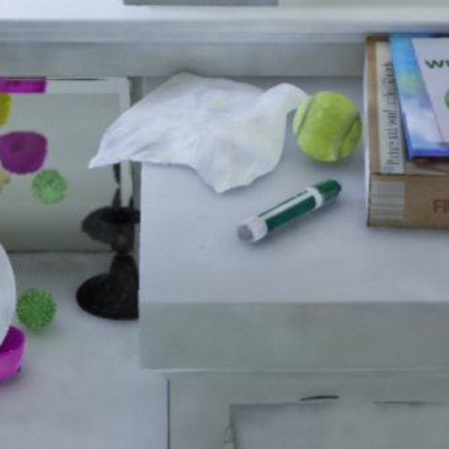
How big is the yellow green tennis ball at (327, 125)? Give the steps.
Actual span: about 6.2 cm
Opposite edges: (303, 101), (352, 150)
Span in the image = sqrt((352 - 303)^2 + (150 - 101)^2) = 69 px
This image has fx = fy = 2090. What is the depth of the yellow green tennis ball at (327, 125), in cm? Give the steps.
Depth = focal length * actual span / span in the image = 2090 * 6.2 / 69 = 187.8 cm
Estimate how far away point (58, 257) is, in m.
2.162
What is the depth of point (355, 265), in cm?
171.9
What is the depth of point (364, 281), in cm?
169.6
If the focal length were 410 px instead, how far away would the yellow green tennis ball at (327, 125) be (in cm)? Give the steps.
Depth = focal length * actual span / span in the image = 410 * 6.2 / 69 = 36.8 cm
